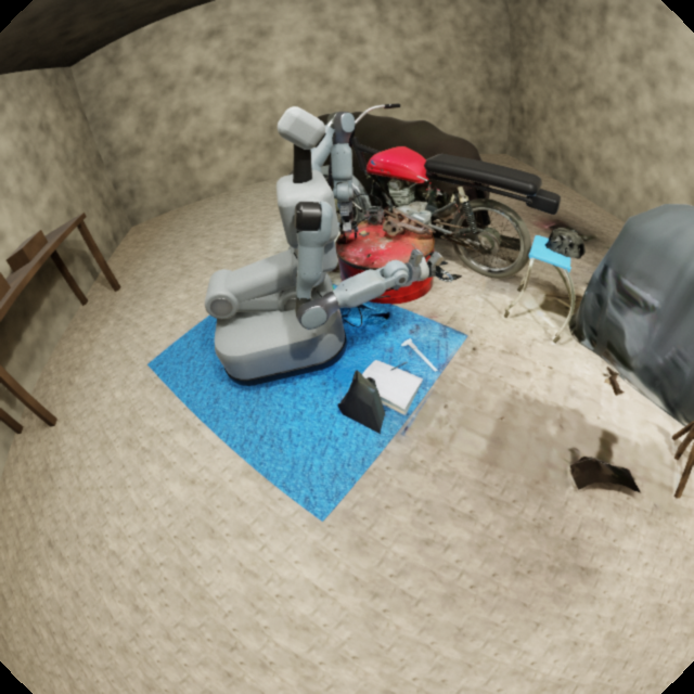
**Question:** Give me the range from the camera to pixel (229,279). Measure in feet.
**Answer:** 4.3 feet

**Question:** Report the depth value at the white notebook located at (387,381). Measure in feet.
**Answer:** 4.5 feet

**Question:** Can you tell how far the blue stool located at (536,247) is from the camera? Measure in feet.
**Answer:** 4.5 feet

